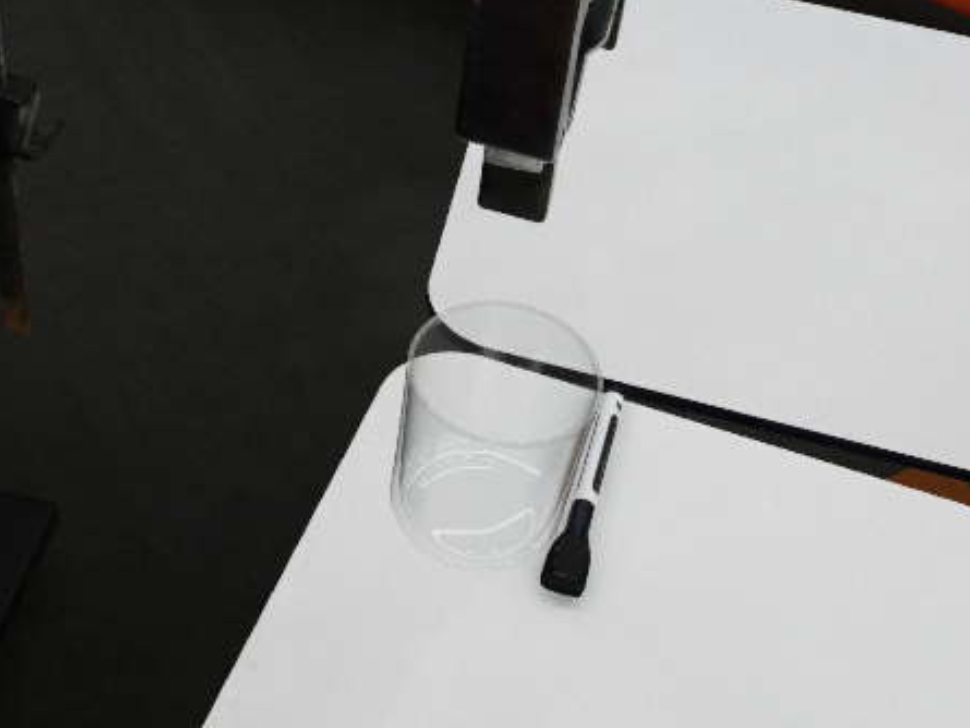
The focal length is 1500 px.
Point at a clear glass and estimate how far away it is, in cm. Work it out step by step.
Position in the image: (504, 393)
Edges: (443, 564), (527, 305)
Size in pixels = sqrt((527 - 443)**2 + (564 - 305)**2) = 272 px
Physical size ~ 11.6 cm
Depth = focal length * physical size / size in pixels = 1500 * 11.6 / 272 = 64.0 cm
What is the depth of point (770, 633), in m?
0.651
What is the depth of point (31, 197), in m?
1.693
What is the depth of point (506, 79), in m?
0.386
